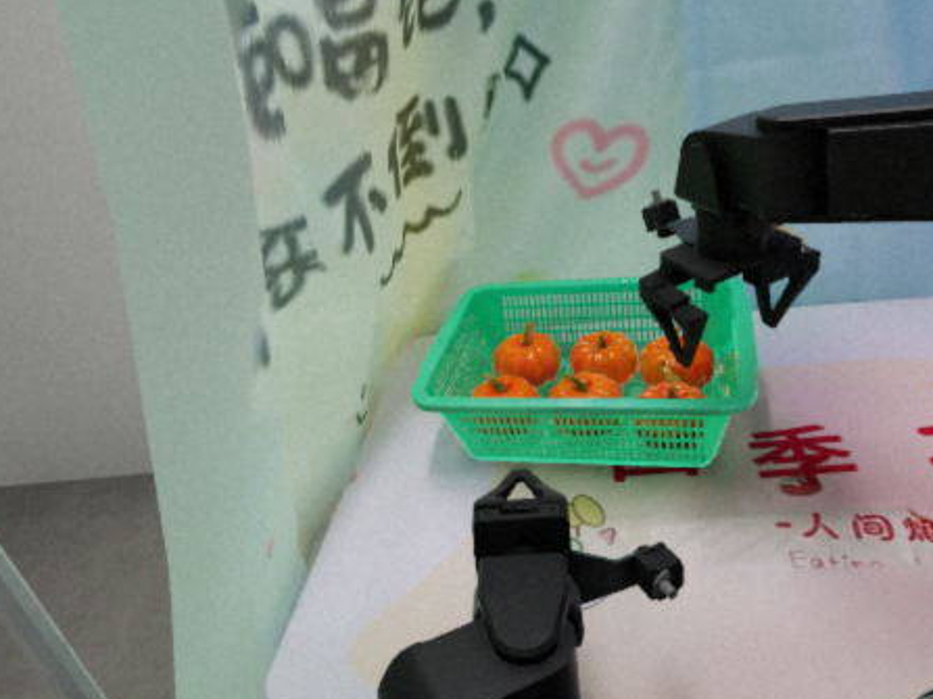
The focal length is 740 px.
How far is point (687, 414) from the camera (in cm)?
68.9
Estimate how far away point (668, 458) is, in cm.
76.2
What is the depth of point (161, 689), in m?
1.515
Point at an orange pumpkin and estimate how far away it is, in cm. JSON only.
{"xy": [543, 362], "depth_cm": 90.0}
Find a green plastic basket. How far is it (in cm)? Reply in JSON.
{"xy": [723, 305], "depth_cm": 88.2}
